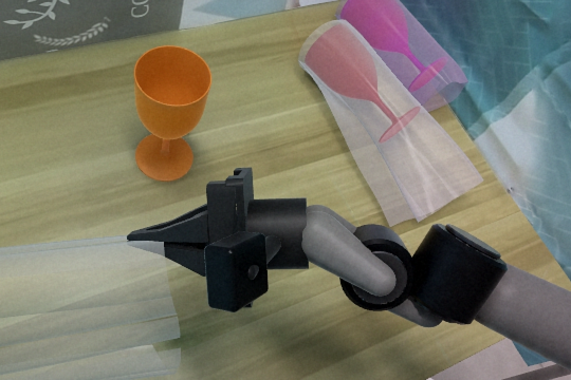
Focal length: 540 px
| the orange wine glass at 166,90 width | 7 centimeters. |
| greater camera distance (the orange wine glass at 166,90, the translucent whitish plastic wrap at 335,60) | The translucent whitish plastic wrap. |
